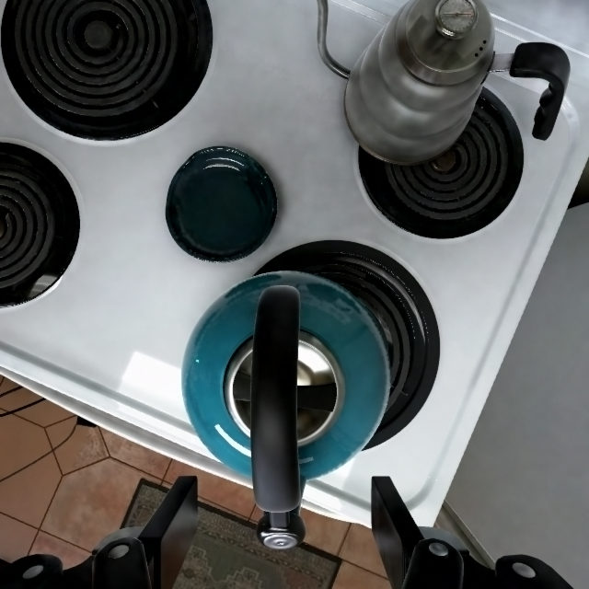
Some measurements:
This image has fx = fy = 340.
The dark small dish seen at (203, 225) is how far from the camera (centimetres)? 39.1 centimetres
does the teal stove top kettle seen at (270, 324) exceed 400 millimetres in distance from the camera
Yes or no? No
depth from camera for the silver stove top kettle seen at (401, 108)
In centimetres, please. 31.7 centimetres
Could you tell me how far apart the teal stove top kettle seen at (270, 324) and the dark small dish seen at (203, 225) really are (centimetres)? 22.3 centimetres
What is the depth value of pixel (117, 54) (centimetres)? 39.1 centimetres
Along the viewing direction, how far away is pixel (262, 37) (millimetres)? 402 millimetres
